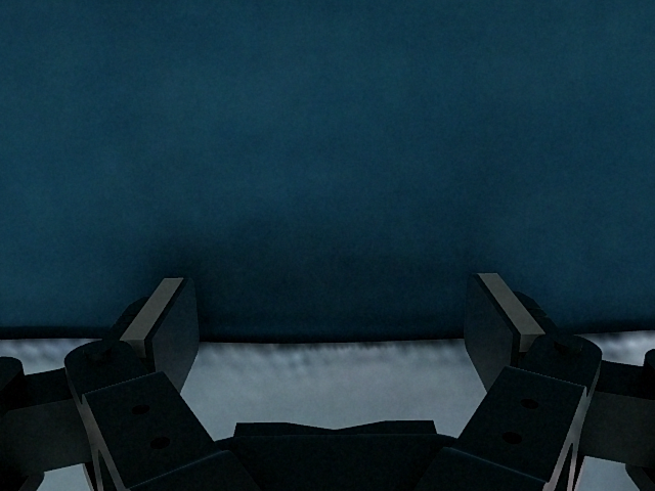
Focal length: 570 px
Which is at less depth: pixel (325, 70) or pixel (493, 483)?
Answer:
pixel (493, 483)
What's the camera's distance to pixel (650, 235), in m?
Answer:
0.158 m
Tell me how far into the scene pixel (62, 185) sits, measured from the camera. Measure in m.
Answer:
0.151 m
